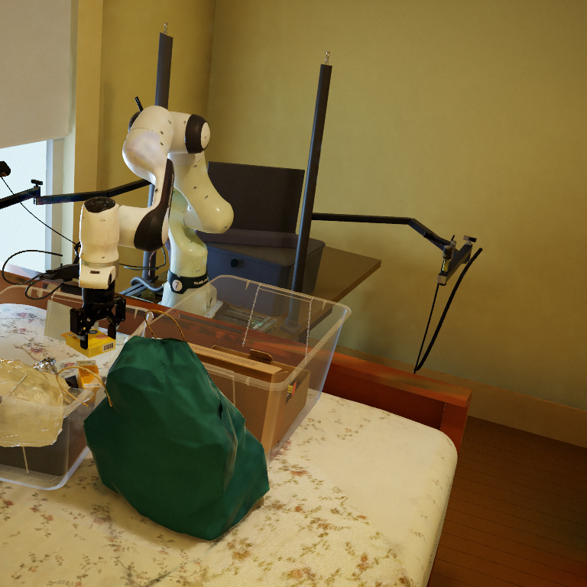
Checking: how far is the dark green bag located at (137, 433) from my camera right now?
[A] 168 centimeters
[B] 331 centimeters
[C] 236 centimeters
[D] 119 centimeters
A
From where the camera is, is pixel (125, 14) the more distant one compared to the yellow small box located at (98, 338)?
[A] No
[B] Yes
B
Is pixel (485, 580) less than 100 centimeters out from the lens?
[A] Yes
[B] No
B
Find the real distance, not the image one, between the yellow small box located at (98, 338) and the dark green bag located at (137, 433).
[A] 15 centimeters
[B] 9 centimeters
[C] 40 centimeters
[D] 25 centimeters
C
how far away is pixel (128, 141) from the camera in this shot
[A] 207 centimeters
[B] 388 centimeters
A
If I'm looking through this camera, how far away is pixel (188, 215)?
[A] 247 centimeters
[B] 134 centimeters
A
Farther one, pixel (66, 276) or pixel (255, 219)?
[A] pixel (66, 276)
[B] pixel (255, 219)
B
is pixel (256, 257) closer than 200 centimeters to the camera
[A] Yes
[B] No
B
